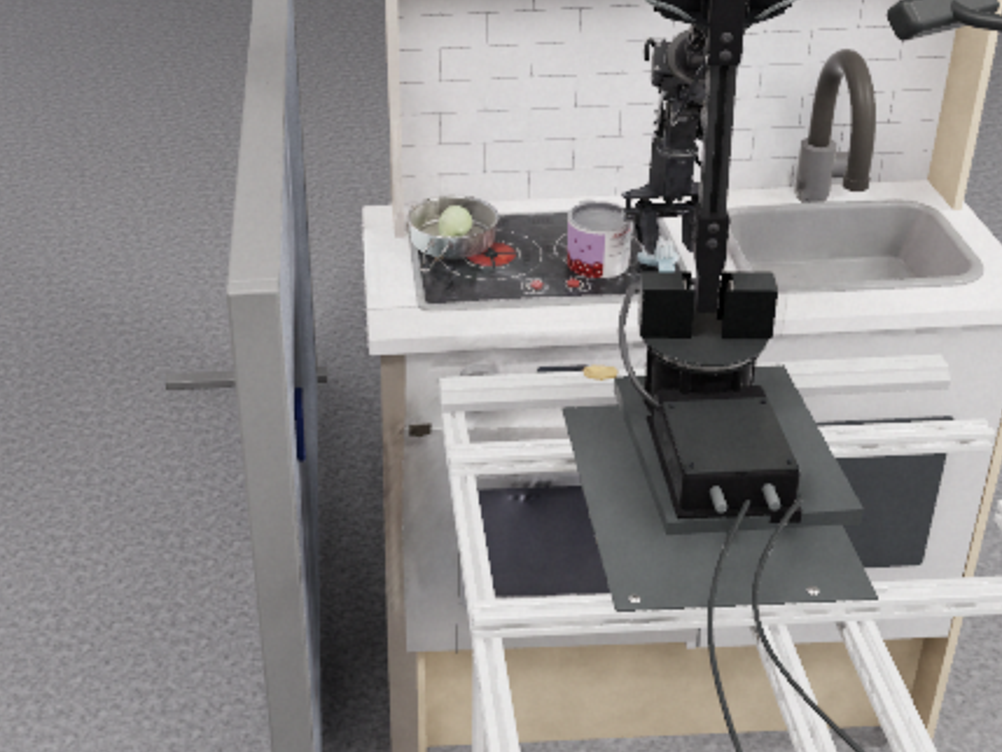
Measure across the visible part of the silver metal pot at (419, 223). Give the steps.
Real size ≈ 9.9 cm
Edges: (411, 241), (497, 211)
Size in pixels = √((497 − 411)² + (241 − 211)²) = 91 px
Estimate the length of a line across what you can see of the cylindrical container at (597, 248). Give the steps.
Real size ≈ 6.2 cm
Edges: (567, 248), (630, 250)
Size in pixels = √((630 − 567)² + (250 − 248)²) = 63 px
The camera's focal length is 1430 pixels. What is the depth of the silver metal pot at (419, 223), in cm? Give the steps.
Depth = focal length × real size / size in pixels = 1430 × 9.9 / 91 = 155.6 cm
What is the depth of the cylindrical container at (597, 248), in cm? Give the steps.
Depth = focal length × real size / size in pixels = 1430 × 6.2 / 63 = 140.7 cm
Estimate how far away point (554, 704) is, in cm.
173.0
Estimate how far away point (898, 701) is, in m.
0.993
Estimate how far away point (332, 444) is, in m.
2.303
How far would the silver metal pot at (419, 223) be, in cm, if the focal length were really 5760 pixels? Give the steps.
Depth = focal length × real size / size in pixels = 5760 × 9.9 / 91 = 626.6 cm
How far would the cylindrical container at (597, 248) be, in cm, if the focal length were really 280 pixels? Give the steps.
Depth = focal length × real size / size in pixels = 280 × 6.2 / 63 = 27.6 cm
